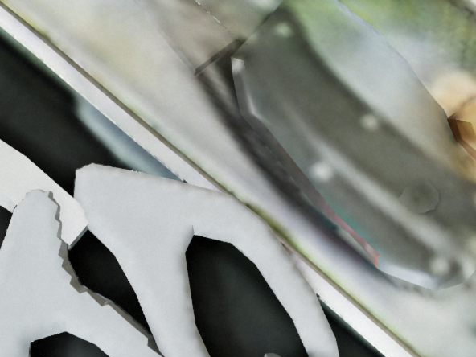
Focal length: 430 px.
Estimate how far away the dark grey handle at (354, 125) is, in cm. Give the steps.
Real span ~ 11.3 cm
Edge pixels: (268, 18), (472, 273)
Span in the image = sqrt((472 - 268)**2 + (273 - 18)**2) = 327 px
Depth = focal length * real span / span in the image = 430 * 11.3 / 327 = 14.9 cm
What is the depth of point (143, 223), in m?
0.125
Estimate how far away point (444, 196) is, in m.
0.150
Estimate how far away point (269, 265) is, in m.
0.123
